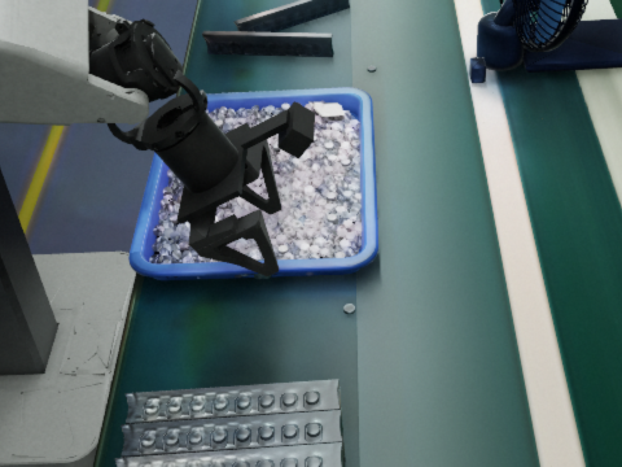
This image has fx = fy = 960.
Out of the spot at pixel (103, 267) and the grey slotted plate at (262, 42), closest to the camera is the grey slotted plate at (262, 42).
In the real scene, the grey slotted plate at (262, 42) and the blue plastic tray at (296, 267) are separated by 1.6 feet, point to point.
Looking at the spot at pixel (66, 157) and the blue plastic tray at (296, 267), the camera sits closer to the blue plastic tray at (296, 267).
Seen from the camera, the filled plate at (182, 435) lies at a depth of 2.7 feet.
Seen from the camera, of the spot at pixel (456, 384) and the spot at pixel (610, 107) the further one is the spot at pixel (610, 107).
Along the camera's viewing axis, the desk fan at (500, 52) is 4.3 feet out.
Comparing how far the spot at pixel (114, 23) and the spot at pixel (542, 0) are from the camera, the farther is the spot at pixel (542, 0).
